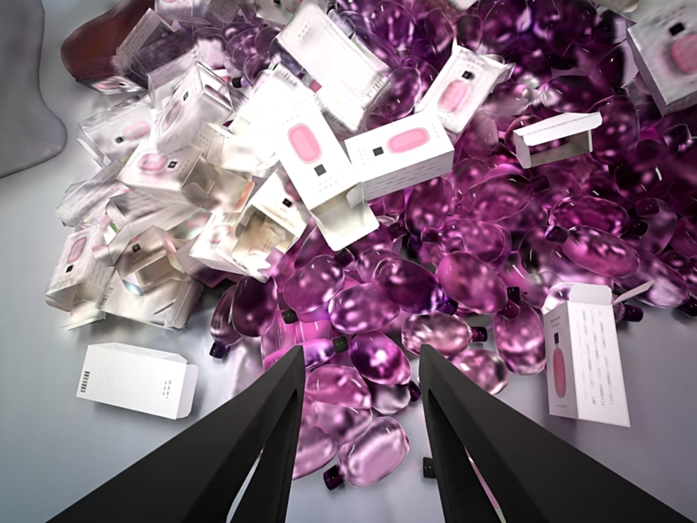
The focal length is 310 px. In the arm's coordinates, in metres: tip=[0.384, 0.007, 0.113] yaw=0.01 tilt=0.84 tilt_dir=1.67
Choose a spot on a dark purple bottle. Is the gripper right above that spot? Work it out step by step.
Dark purple bottle: at (425, 290)
Going straight down, the gripper lands at: (380, 377)
Gap right in the image ≈ 0.041 m
Gap up in the image ≈ 0.064 m
Image right, in the arm's axes = (cos(yaw), sin(yaw)) = (cos(0.01), sin(0.01)) = (1.000, 0.010)
Image up, in the arm's axes = (-sin(yaw), cos(yaw)) = (-0.010, 1.000)
Move = gap right * image right + gap up * image up = 0.041 * (1.000, 0.010) + 0.064 * (-0.010, 1.000) = (0.040, 0.064) m
Goal = tip + move = (0.384, 0.007) + (0.040, 0.064) = (0.424, 0.071) m
Distance to move = sqrt(0.040^2 + 0.064^2) = 0.075 m
Lined up (within 0.02 m)? 0.075 >= 0.02, so no
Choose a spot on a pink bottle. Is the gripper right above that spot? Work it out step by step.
Pink bottle: at (482, 293)
Going straight down, the gripper lands at: (380, 377)
Gap right in the image ≈ 0.084 m
Gap up in the image ≈ 0.059 m
Image right, in the arm's axes = (cos(yaw), sin(yaw)) = (cos(0.01), sin(0.01)) = (1.000, 0.010)
Image up, in the arm's axes = (-sin(yaw), cos(yaw)) = (-0.010, 1.000)
Move = gap right * image right + gap up * image up = 0.084 * (1.000, 0.010) + 0.059 * (-0.010, 1.000) = (0.083, 0.060) m
Goal = tip + move = (0.384, 0.007) + (0.083, 0.060) = (0.467, 0.067) m
Distance to move = sqrt(0.083^2 + 0.060^2) = 0.102 m
Lined up (within 0.02 m)? 0.102 >= 0.02, so no
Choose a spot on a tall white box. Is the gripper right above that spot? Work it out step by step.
Tall white box: at (319, 42)
Going straight down, the gripper lands at: (380, 377)
Gap right in the image ≈ -0.043 m
Gap up in the image ≈ 0.299 m
Image right, in the arm's axes = (cos(yaw), sin(yaw)) = (cos(0.01), sin(0.01)) = (1.000, 0.010)
Image up, in the arm's axes = (-sin(yaw), cos(yaw)) = (-0.010, 1.000)
Move = gap right * image right + gap up * image up = -0.043 * (1.000, 0.010) + 0.299 * (-0.010, 1.000) = (-0.046, 0.299) m
Goal = tip + move = (0.384, 0.007) + (-0.046, 0.299) = (0.338, 0.306) m
Distance to move = sqrt((-0.046)^2 + 0.299^2) = 0.303 m
Lined up (within 0.02 m)? 0.303 >= 0.02, so no
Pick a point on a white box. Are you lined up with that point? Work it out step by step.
White box: at (568, 339)
Going straight down, the gripper lands at: (380, 377)
Gap right in the image ≈ 0.135 m
Gap up in the image ≈ 0.024 m
Image right, in the arm's axes = (cos(yaw), sin(yaw)) = (cos(0.01), sin(0.01)) = (1.000, 0.010)
Image up, in the arm's axes = (-sin(yaw), cos(yaw)) = (-0.010, 1.000)
Move = gap right * image right + gap up * image up = 0.135 * (1.000, 0.010) + 0.024 * (-0.010, 1.000) = (0.135, 0.025) m
Goal = tip + move = (0.384, 0.007) + (0.135, 0.025) = (0.519, 0.032) m
Distance to move = sqrt(0.135^2 + 0.025^2) = 0.137 m
Lined up (within 0.02 m)? 0.137 >= 0.02, so no
